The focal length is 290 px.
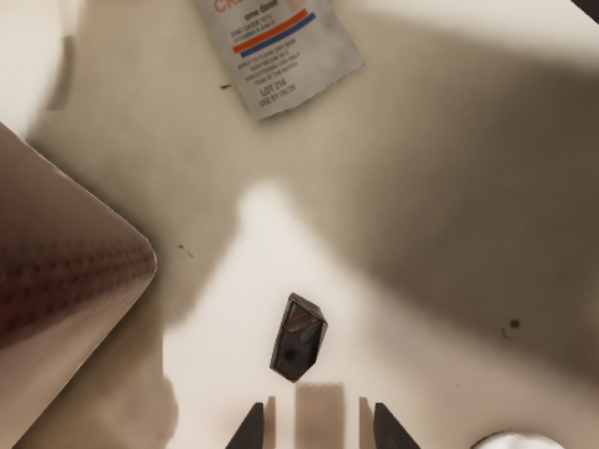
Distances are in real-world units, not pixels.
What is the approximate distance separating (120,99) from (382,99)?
0.467 ft

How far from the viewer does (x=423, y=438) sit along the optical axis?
5.91 inches

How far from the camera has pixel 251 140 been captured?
154 millimetres

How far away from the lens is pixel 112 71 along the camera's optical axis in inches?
6.38

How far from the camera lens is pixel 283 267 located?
155 mm

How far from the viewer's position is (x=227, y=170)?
157 mm

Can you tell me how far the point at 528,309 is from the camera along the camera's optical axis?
141 millimetres

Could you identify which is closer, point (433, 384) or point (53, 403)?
point (433, 384)

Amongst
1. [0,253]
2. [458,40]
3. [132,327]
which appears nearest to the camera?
[0,253]

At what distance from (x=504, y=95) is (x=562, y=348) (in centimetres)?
12.8

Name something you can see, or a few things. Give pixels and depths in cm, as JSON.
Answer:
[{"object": "small black block", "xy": [295, 362], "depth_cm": 14.6}]

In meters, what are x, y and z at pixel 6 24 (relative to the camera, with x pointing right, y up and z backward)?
(-0.166, 0.114, -0.169)

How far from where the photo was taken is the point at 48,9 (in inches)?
6.50

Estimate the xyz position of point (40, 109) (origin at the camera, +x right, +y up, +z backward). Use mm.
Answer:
(-147, 66, -168)

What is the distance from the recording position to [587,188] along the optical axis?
0.445 ft

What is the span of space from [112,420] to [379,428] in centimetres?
15.8

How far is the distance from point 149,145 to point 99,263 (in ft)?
0.247

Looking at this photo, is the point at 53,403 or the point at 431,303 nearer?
the point at 431,303
